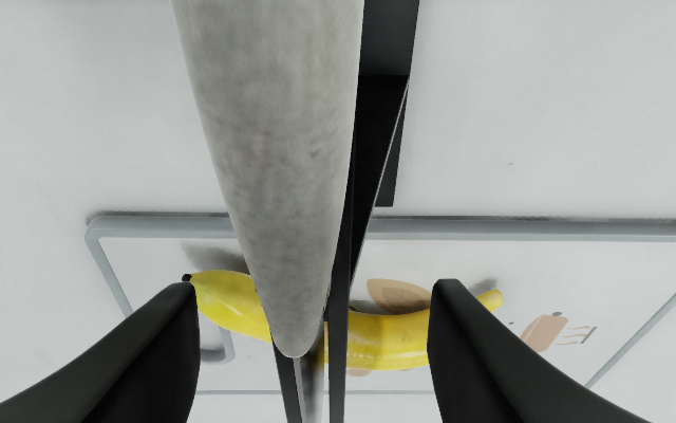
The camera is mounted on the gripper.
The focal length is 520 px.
- What is the distance between the camera and the spot at pixel x=637, y=388? (Unit: centimetres)
- About 48.4 cm
- What is the distance between the camera and the knife located at x=288, y=113? (Unit: centimetres)
- About 5.0 cm
- Kindly provide the distance between the spot at pixel x=412, y=160 and the knife located at x=288, y=113. (Unit: centimetres)
- About 21.4 cm
- How far does the spot at pixel x=412, y=160 lie from the point of view of this shot? (Unit: centimetres)
- About 25.9 cm
